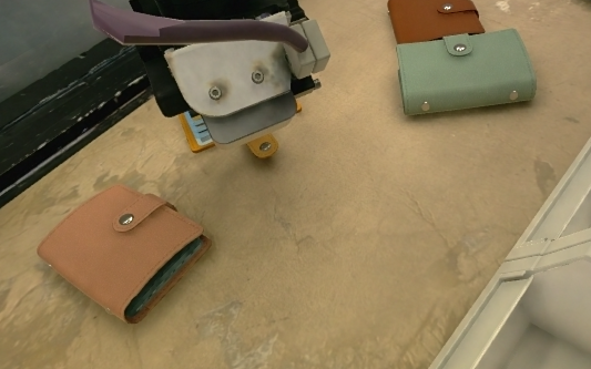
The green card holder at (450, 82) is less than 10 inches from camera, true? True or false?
false
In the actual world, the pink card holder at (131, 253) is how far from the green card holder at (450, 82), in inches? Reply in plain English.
Looks like 10.8 inches.
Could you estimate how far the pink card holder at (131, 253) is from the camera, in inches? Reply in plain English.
It's roughly 12.8 inches from the lens.
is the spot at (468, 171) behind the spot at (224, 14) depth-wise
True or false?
true
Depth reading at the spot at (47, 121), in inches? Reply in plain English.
Maybe 19.8 inches.
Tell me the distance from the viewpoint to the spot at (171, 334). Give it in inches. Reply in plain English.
That's 11.9 inches.
